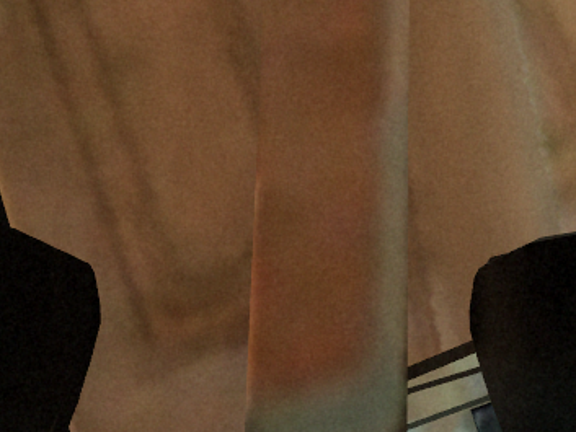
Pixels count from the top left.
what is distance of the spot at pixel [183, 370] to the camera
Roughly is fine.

4 inches

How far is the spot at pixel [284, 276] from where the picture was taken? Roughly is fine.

4 inches

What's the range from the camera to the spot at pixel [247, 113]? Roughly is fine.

4 inches

